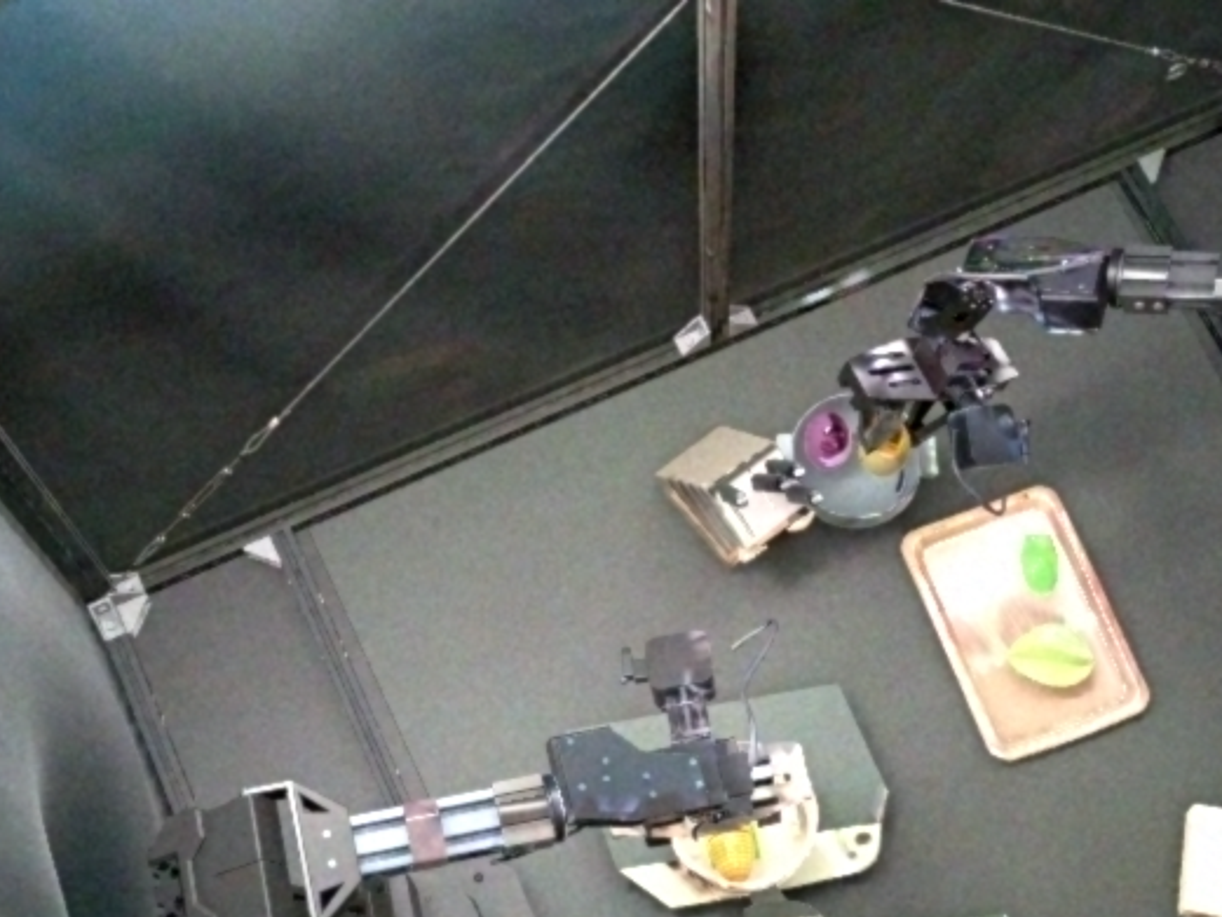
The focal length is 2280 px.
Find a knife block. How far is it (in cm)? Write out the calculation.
Position in the image: (695, 496)
Edge pixels: (700, 441), (771, 536)
Span in pixels = √((771 − 700)² + (536 − 441)²) = 119 px
Real span ≈ 10.7 cm
Depth = focal length × real span ÷ span in pixels = 2280 × 10.7 ÷ 119 = 205.0 cm
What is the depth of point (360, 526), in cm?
205.3
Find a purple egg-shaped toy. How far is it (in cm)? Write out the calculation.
Position in the image: (833, 442)
Edge pixels: (827, 411), (827, 471)
Span in pixels = 471 − 411 = 60 px
Real span ≈ 5.5 cm
Depth = focal length × real span ÷ span in pixels = 2280 × 5.5 ÷ 60 = 209.0 cm
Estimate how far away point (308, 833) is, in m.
1.49
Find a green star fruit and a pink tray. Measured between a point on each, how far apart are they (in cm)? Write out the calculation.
Green star fruit: at (1044, 660), depth ≈ 195.8 cm
Pink tray: at (998, 610), depth ≈ 201.0 cm
Difference across the image ≈ 5.1 cm
Depth difference = 201.0 − 195.8 = 5.2 cm
Distance = √(difference across the image² + depth difference²) = √(5.1² + 5.2²) = 7.3 cm
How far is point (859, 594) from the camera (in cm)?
202.0
